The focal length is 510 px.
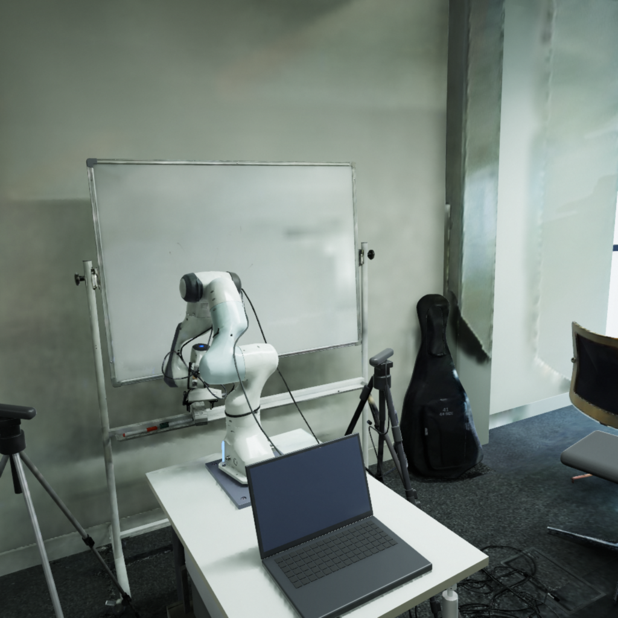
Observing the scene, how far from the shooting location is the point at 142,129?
2262mm

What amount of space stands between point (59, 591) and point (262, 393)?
1232 mm

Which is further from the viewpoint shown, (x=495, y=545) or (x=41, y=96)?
(x=495, y=545)

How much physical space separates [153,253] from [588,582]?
2.238 metres

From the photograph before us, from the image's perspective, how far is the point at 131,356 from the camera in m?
2.093

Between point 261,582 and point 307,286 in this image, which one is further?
point 307,286

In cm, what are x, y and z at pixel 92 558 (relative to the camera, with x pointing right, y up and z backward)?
(-100.0, -115.0, -237.2)

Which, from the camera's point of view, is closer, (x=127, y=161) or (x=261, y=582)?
(x=261, y=582)

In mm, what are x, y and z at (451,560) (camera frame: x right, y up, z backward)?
(337, -598, -1220)

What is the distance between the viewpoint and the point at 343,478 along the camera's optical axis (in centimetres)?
135.1

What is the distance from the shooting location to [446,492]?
2.824 metres

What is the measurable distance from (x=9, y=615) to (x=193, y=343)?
4.219 ft

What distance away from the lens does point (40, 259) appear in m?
2.159

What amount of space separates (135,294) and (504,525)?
2.047 meters

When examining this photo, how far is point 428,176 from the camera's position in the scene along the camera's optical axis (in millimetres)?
3021

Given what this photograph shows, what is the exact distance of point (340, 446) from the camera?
1357 mm

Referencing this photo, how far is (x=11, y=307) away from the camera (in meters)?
2.137
